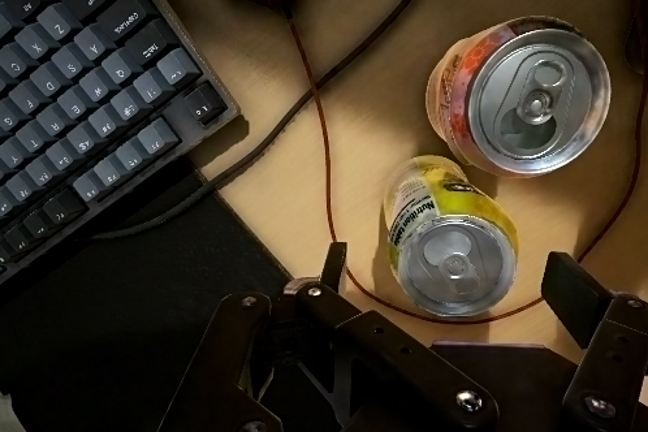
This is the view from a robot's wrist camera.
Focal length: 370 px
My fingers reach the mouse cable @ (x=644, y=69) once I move 136 mm right, 79 mm up and 92 mm forward.
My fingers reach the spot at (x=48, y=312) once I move 307 mm left, 112 mm down and 111 mm forward.
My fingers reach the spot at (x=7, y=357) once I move 358 mm left, 158 mm down and 110 mm forward.
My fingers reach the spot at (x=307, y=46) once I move 76 mm left, 94 mm up and 118 mm forward.
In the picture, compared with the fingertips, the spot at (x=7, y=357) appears lower.
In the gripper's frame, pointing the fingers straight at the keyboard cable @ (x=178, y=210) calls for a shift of 177 mm left and 17 mm down.
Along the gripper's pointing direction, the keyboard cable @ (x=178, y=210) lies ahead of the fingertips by 106 mm.
